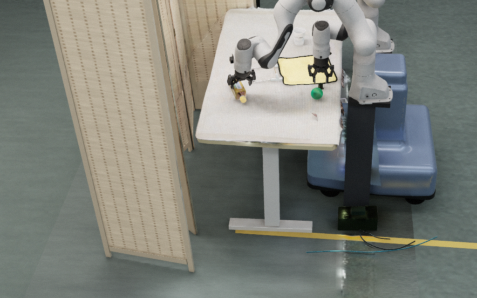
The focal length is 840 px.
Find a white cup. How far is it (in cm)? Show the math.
Pixel: (298, 32)
Edges: (299, 27), (299, 45)
Span in the image = 45 − 27 = 18 px
Actual span ≈ 10.3 cm
Distance from the camera = focal length × actual span ÷ span in the image = 840 × 10.3 ÷ 18 = 480.7 cm
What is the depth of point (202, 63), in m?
5.421
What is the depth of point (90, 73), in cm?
379.0
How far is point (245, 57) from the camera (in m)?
4.083
